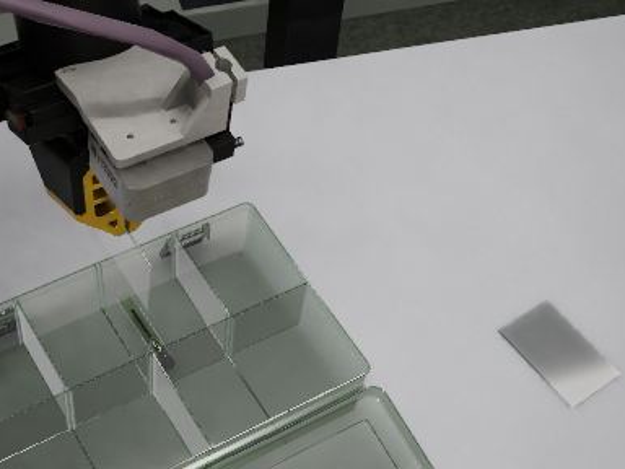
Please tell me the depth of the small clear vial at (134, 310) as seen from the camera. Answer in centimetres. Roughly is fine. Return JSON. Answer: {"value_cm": 73}
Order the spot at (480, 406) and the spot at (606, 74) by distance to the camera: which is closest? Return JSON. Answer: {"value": "spot at (480, 406)"}
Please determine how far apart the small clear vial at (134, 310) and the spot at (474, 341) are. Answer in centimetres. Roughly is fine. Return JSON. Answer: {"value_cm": 19}
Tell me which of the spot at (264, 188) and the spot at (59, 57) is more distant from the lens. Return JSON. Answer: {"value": "spot at (264, 188)"}
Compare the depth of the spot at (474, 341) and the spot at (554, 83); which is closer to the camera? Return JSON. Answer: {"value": "spot at (474, 341)"}
